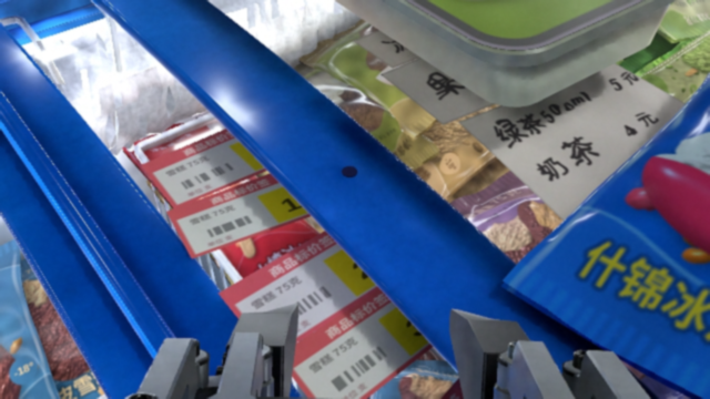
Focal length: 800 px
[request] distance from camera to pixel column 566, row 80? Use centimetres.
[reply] 35 cm
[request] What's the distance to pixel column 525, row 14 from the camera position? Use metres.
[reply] 0.33 m
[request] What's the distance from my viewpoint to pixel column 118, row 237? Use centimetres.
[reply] 33 cm
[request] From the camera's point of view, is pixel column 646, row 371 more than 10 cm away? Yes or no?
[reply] Yes
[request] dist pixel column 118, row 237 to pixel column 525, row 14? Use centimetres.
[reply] 19 cm
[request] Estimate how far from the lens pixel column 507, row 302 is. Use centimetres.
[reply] 28 cm
